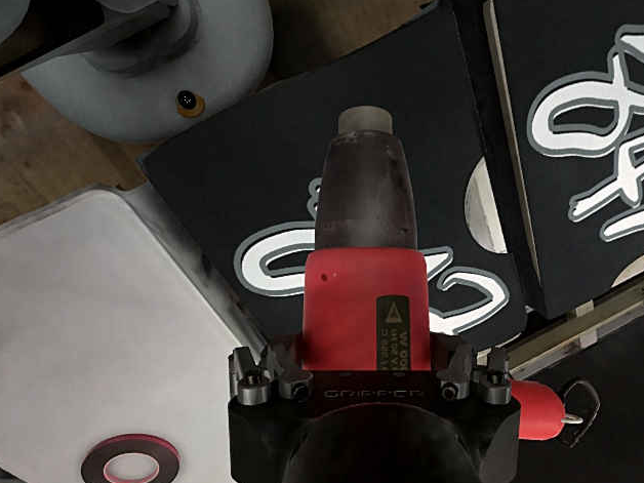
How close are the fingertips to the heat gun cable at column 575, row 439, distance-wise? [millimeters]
The separation between the fingertips and the heat gun cable at column 575, row 439 measures 268 millimeters.
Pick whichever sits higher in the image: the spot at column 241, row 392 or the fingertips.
The fingertips are higher in the image.
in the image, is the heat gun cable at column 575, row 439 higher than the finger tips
No.
